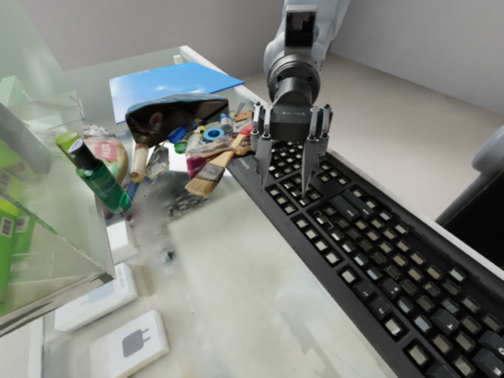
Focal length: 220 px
I need the actual distance from the green bottle at [98, 173] to the paint brush at [197, 184], not the on-screen one. Reply in plain English. Answer: About 13.3 cm apart.
Along its longest axis, how long is the green bottle at [98, 173]? Reply in plain English. Answer: Around 13.2 cm, longest side.
Does the green bottle at [98, 173] have a width larger than 2 cm? Reply YES or NO. Answer: YES
Please compare the green bottle at [98, 173] and the paint brush at [197, 184] and say which is nearer to the camera. Reply in plain English. Answer: Looks like the green bottle.
